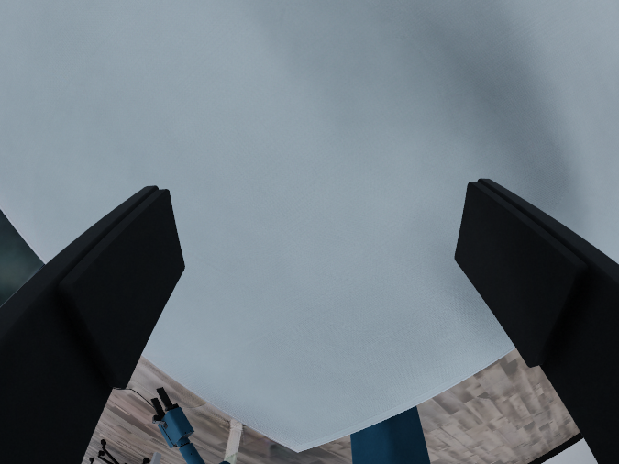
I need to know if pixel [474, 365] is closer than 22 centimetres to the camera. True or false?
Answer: False
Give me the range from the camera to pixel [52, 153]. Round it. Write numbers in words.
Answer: Twenty-five centimetres
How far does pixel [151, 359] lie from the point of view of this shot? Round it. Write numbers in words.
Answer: Thirty-six centimetres
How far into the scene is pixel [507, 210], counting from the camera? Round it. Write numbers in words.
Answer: Six centimetres
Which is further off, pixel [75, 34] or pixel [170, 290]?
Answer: Pixel [75, 34]
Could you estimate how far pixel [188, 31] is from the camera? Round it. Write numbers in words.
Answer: Twenty-one centimetres
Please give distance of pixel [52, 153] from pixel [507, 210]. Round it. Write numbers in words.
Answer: Thirty-six centimetres
